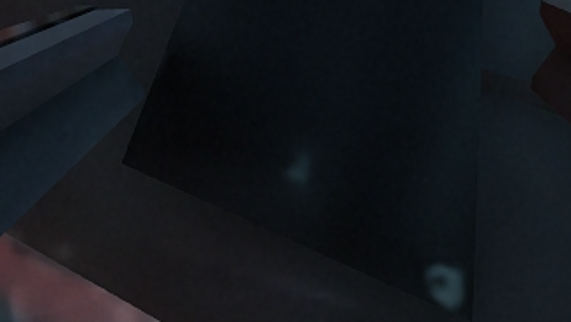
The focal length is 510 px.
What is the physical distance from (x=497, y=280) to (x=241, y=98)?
83 mm

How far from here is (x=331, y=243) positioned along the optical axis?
0.111 m

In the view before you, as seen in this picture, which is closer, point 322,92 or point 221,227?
point 322,92

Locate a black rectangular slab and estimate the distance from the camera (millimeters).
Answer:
(379, 174), 111 millimeters

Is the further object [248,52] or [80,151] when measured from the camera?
[248,52]

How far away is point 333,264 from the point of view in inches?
5.59

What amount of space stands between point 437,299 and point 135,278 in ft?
0.289

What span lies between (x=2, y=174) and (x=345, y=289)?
9.1 centimetres

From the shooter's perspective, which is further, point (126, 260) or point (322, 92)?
point (126, 260)

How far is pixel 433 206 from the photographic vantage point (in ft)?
0.354

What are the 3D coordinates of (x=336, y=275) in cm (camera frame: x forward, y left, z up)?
(14.2, -1.4, -3.0)

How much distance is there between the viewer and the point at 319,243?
111 mm

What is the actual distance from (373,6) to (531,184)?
7.1 centimetres

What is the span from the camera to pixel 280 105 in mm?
116

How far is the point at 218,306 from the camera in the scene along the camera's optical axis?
14.7 cm

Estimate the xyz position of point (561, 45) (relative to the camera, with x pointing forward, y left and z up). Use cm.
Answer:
(10.2, -5.9, 2.4)

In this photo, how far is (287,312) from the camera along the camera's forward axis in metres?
0.142

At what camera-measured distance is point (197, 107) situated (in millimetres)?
119
